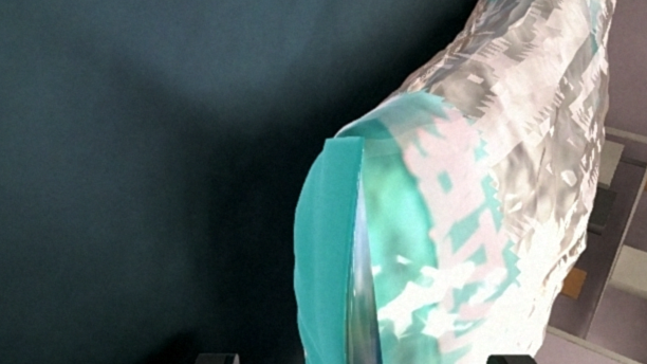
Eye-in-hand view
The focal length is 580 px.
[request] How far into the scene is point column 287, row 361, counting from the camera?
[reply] 6.6 inches
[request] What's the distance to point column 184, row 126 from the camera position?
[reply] 3.8 inches
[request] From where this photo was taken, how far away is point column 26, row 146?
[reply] 2.9 inches
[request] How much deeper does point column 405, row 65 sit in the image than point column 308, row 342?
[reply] 2.6 inches
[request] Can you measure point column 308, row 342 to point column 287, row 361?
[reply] 2.5 inches
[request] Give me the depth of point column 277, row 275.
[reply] 5.7 inches
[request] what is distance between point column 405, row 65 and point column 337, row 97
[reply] 1.6 inches
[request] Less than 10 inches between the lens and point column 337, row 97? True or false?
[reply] true
